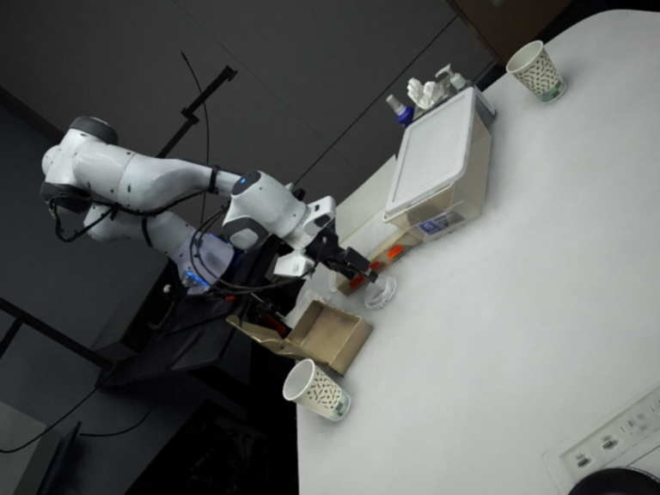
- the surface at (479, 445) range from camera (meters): 0.79
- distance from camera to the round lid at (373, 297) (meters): 1.22
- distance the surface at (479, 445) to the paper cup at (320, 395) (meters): 0.33
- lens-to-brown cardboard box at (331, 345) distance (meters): 1.26
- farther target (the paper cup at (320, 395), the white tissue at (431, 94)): white tissue
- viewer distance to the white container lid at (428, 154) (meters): 1.21
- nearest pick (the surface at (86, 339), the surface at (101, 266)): surface at (86, 339)
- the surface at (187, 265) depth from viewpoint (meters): 1.58
